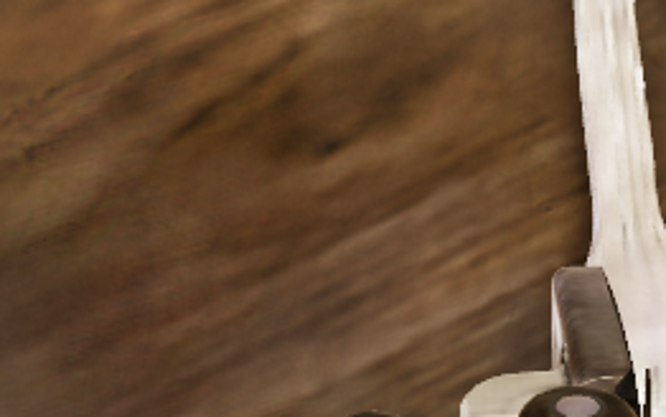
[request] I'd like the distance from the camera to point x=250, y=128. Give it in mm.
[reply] 225
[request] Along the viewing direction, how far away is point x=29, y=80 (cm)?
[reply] 22.0
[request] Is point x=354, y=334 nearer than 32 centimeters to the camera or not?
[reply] yes
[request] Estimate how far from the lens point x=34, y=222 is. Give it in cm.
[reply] 22.6
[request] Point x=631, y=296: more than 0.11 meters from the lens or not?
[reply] yes
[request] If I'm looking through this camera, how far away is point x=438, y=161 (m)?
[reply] 0.230
